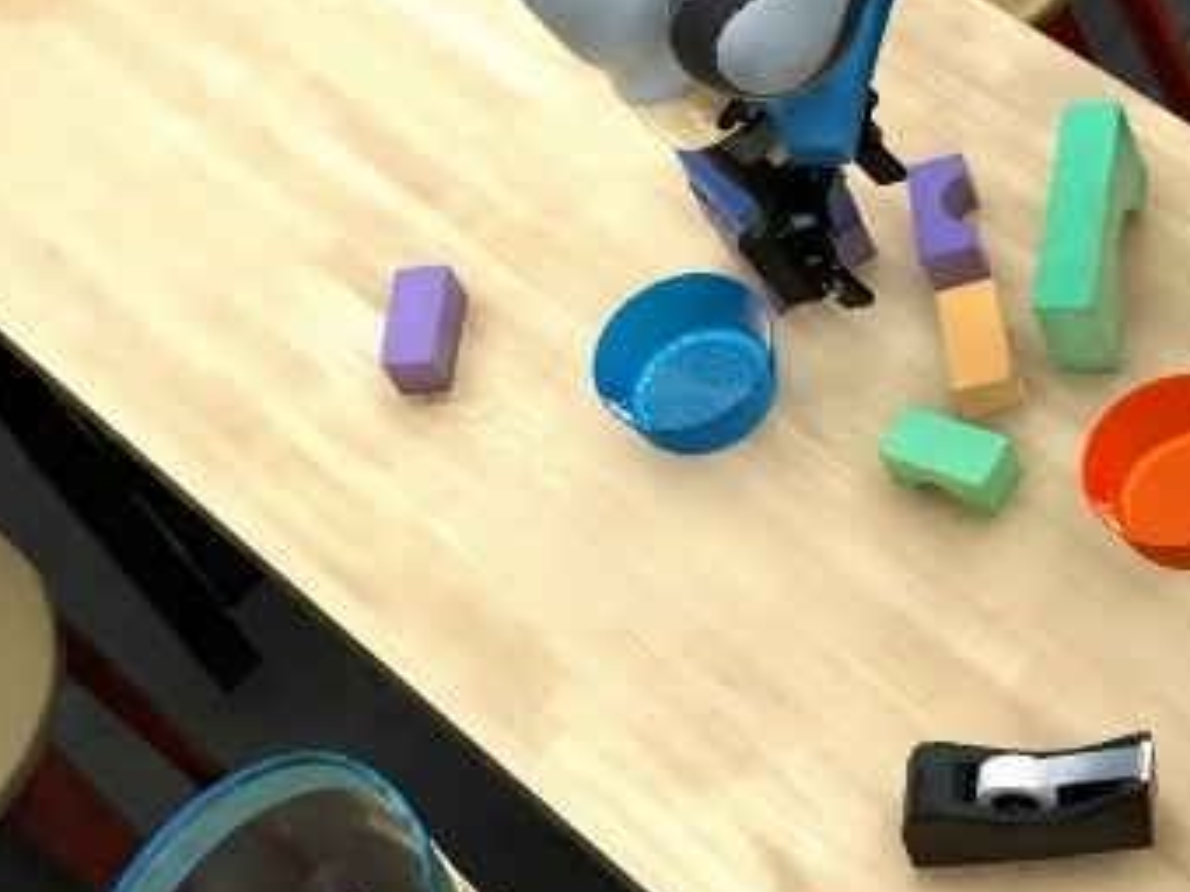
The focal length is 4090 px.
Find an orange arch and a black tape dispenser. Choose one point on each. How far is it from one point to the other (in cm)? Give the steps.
Orange arch: at (999, 383), depth ≈ 249.1 cm
Black tape dispenser: at (992, 809), depth ≈ 230.4 cm
Gap in the image plane ≈ 23.6 cm
Depth gap = 249.1 - 230.4 = 18.7 cm
Total distance = sqrt(gap in the image plane^2 + depth gap^2) = sqrt(23.6^2 + 18.7^2) = 30.1 cm
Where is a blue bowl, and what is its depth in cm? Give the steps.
Position in the image: (645, 376)
Edges: (684, 272), (684, 453)
Span in the image = 453 - 272 = 181 px
Real span ≈ 12.1 cm
Distance = focal length * real span / span in the image = 4090 * 12.1 / 181 = 273.4 cm
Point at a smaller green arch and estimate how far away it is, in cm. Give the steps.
Position in the image: (939, 439)
Edges: (885, 437), (1018, 484)
Span in the image = sqrt((1018 - 885)^2 + (484 - 437)^2) = 141 px
Real span ≈ 8.5 cm
Distance = focal length * real span / span in the image = 4090 * 8.5 / 141 = 246.6 cm
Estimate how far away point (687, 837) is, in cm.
241.8
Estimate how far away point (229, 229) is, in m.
2.81
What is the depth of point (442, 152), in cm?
278.8
